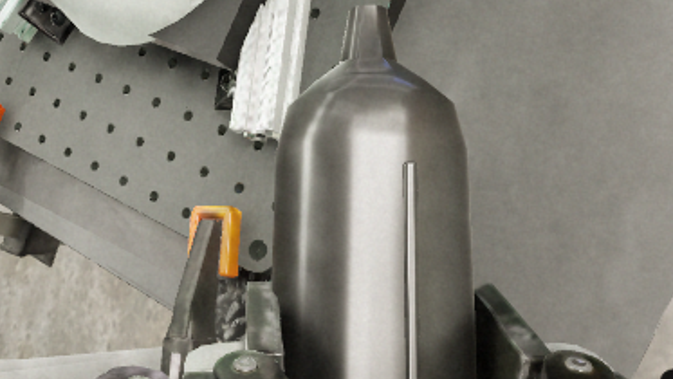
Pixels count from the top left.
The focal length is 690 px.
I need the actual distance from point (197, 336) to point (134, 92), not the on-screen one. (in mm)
roughly 161 mm
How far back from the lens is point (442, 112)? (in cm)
Looks like 15.6 cm.
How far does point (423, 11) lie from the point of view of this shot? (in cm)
Close to 36.5 cm.
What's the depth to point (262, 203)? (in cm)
It's 36.2 cm away.
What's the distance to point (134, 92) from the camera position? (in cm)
Roughly 40.9 cm.
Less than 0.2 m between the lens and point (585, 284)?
No
